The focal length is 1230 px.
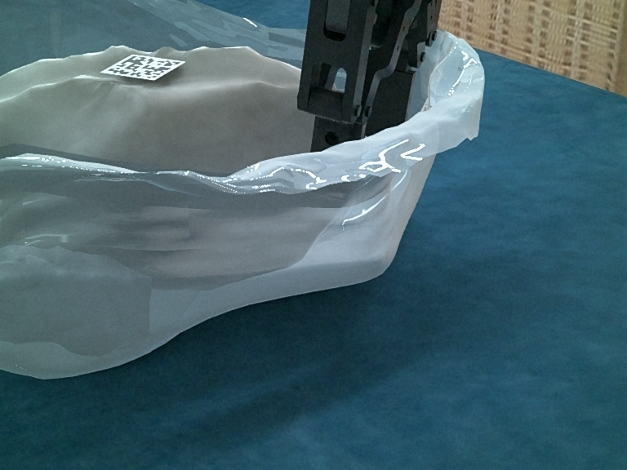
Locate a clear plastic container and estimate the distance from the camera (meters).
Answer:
[188, 240], 0.499 meters

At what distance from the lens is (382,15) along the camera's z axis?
1.720 ft

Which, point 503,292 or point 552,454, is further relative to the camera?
point 503,292

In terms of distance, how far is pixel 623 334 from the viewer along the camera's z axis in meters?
0.585

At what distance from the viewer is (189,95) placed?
586 mm

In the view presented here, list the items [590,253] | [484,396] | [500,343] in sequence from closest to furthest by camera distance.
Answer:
[484,396], [500,343], [590,253]

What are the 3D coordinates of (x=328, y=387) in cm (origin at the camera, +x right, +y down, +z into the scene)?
(0.7, 6.8, 54.4)

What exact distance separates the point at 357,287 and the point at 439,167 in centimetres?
16.6

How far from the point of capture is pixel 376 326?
0.592 meters

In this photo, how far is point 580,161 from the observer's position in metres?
0.776

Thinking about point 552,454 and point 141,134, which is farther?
point 141,134

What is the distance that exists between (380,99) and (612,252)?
156mm

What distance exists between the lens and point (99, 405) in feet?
1.747

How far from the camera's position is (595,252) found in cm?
66.2

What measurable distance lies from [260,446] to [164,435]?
41 millimetres

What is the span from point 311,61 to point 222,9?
0.607 metres

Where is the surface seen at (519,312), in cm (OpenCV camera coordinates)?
(10.1, 3.8, 60.4)

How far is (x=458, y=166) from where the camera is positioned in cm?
77.0
